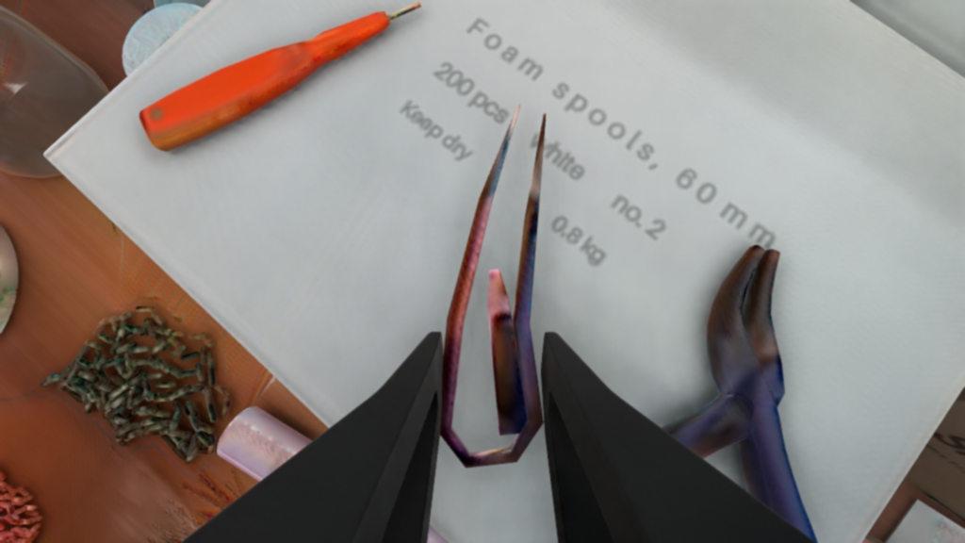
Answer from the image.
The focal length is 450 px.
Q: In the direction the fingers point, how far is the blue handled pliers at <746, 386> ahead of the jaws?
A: around 1.1 cm
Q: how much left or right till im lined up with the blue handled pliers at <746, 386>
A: right by 7.9 cm
